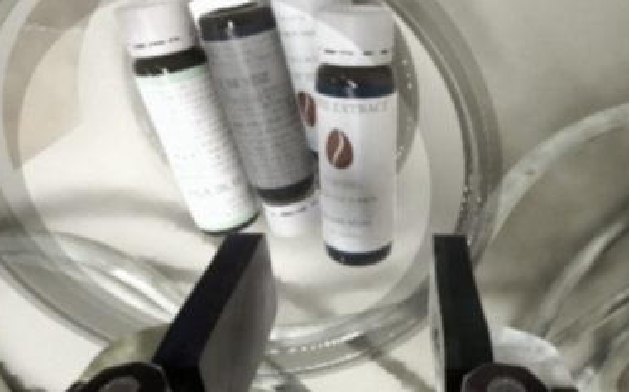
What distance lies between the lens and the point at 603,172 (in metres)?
0.20

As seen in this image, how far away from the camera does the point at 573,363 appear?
0.824 feet

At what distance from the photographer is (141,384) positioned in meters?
0.07

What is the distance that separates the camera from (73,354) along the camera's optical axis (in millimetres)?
254

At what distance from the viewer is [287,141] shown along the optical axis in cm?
16.9

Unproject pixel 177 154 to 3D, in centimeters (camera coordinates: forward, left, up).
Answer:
(17.3, 4.2, 1.3)

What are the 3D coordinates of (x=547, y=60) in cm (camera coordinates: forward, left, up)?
(17.5, -8.8, 5.1)

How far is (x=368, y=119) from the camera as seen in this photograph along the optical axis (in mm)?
139

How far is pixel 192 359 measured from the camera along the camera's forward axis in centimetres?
7.5

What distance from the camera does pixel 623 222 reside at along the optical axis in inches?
7.75
